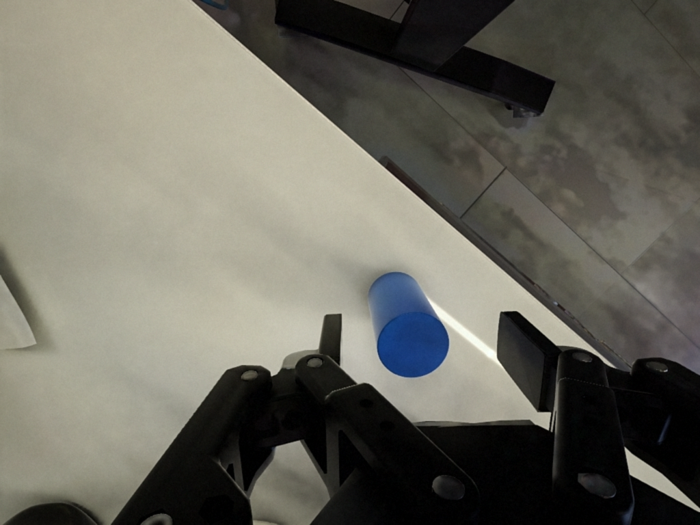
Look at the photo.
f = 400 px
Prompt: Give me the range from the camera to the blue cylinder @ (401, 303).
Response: 6.8 inches

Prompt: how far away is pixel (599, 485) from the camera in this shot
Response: 2.7 inches

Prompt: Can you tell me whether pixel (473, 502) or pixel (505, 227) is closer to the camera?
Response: pixel (473, 502)

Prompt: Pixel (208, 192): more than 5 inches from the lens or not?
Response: yes

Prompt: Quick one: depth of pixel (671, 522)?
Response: 2.7 inches

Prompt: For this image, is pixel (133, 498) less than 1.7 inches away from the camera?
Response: no

